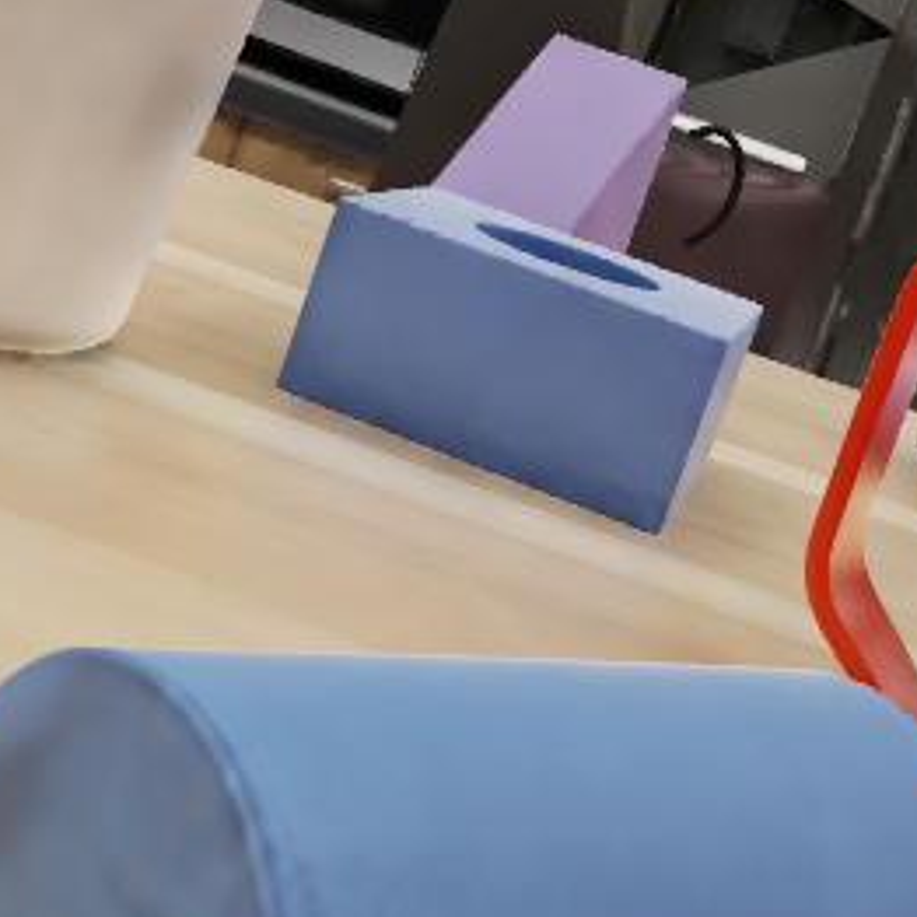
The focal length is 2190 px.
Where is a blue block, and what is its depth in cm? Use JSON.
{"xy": [572, 404], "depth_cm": 38.8}
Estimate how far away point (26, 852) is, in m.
0.137
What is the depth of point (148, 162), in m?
0.360
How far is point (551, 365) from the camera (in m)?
0.389
